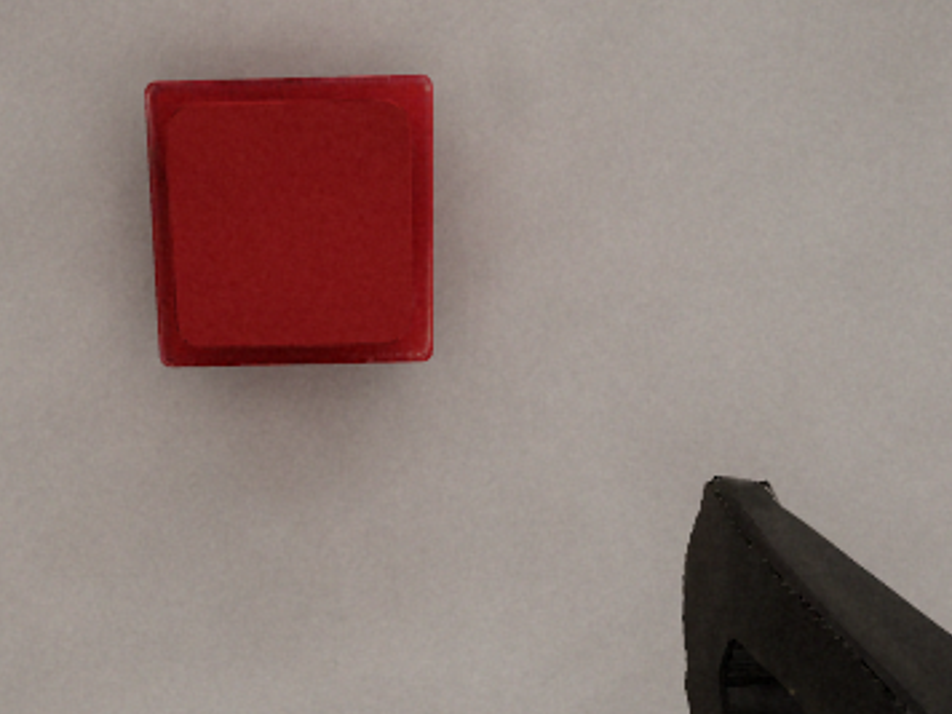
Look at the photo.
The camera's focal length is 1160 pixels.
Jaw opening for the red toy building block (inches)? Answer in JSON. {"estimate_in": 1.2}
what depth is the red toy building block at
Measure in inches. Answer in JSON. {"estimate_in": 4.9}
